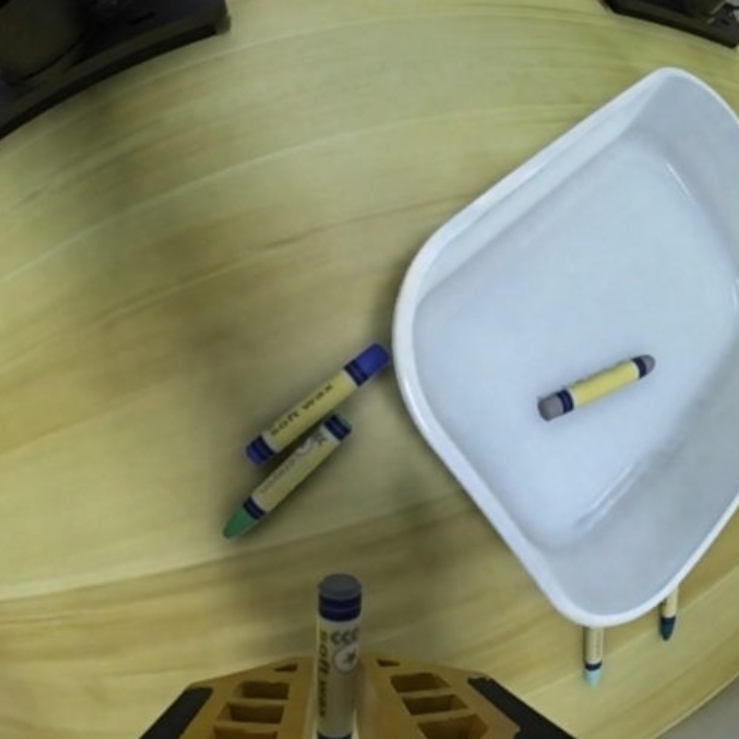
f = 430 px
what is distance of the dark slate-gray crayon @ [340, 619] to the camera
Report lengths in cm. Number only.
8.2

How far does the green crayon @ [337, 421] lie from the point of view of this shot (cm)? Number only.
16.6

When you look at this photo, can you tell me which of the two, the white plastic storage box @ [687, 227] or the bright blue crayon @ [296, 416], is positioned farther away from the camera that took it?
white plastic storage box

How far back from the lens is the spot at [446, 642] (cm)? Number only.
17.8

Would the spot at [284, 711] be farther from the viewpoint than the spot at [236, 646]?
no

Depth estimate for the spot at [176, 26], please. Report lengths in cm. Number only.
15.4

How far into the scene is the spot at [248, 367], counting from the camera (cm)? Number only.
17.3

